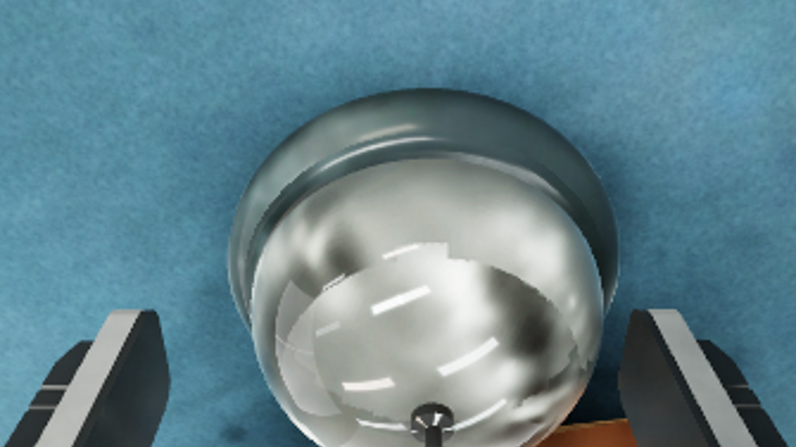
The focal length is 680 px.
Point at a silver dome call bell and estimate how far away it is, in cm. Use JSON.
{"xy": [362, 265], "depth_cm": 10.5}
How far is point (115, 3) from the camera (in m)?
0.119
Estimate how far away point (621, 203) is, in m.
0.137
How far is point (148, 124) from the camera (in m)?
0.130
